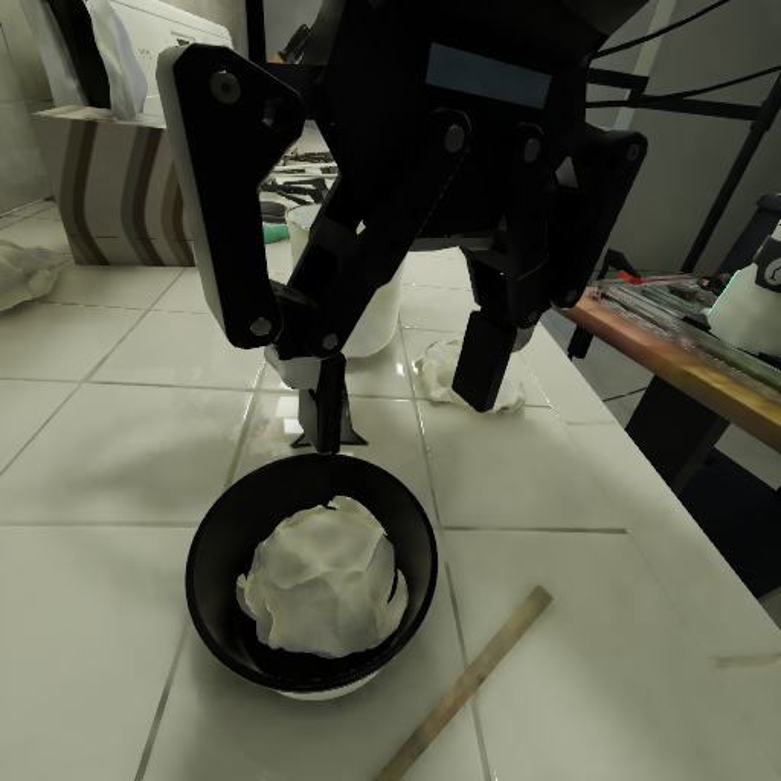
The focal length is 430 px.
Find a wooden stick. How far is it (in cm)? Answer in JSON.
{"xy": [475, 679], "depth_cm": 16.3}
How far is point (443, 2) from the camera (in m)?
0.087
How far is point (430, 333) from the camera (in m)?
0.399
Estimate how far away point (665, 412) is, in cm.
69.5
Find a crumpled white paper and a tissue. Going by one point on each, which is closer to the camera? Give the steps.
Crumpled white paper: at (330, 594), depth ≈ 14.8 cm
Tissue: at (113, 48), depth ≈ 36.8 cm
Comparison: 14.8 < 36.8
Answer: crumpled white paper
